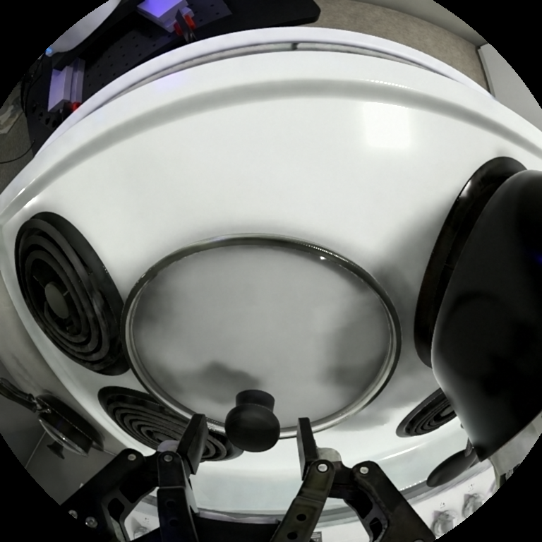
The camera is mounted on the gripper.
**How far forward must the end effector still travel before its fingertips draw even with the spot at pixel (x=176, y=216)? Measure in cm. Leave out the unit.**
0.7

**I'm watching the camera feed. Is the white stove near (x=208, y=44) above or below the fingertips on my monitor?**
above

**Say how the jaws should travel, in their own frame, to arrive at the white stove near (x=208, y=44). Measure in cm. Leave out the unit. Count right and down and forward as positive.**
[-4.1, -29.5, 0.8]

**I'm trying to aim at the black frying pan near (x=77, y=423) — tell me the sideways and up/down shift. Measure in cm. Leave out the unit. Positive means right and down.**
[-36.9, 20.7]

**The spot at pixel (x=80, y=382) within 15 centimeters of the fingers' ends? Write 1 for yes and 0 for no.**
0

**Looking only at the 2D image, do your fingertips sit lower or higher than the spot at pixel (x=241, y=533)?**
higher

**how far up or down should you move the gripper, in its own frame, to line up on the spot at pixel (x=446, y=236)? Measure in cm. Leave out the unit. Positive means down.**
-12.3

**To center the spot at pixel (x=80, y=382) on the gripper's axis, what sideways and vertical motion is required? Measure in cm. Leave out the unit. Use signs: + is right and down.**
[-26.8, 7.1]

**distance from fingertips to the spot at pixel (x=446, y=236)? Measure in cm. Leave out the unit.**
18.2

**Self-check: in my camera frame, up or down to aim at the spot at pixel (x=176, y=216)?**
up

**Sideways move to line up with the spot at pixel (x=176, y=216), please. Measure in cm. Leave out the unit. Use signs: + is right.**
-4.3

